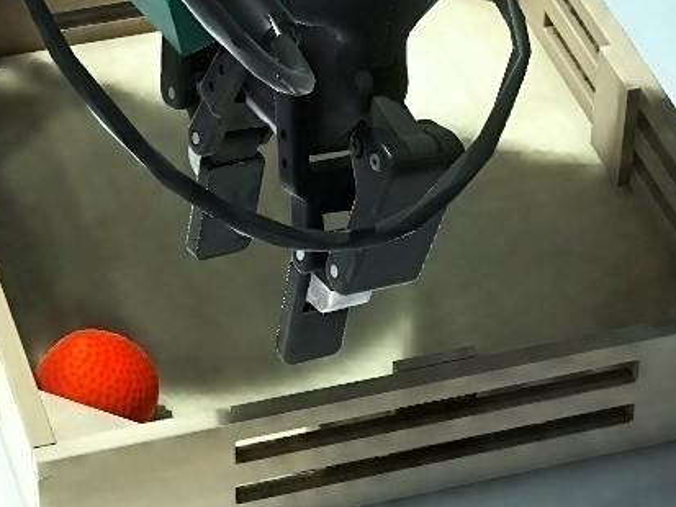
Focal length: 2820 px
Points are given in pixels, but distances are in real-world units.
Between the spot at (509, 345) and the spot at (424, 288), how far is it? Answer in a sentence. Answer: The spot at (509, 345) lies at a distance from the spot at (424, 288) of about 45 millimeters.
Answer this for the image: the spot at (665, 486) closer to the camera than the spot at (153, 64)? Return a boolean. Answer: True
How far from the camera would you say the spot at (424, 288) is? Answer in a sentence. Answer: The spot at (424, 288) has a depth from the camera of 1075 millimeters.
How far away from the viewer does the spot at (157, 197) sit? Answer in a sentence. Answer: The distance from the camera to the spot at (157, 197) is 1114 millimeters.
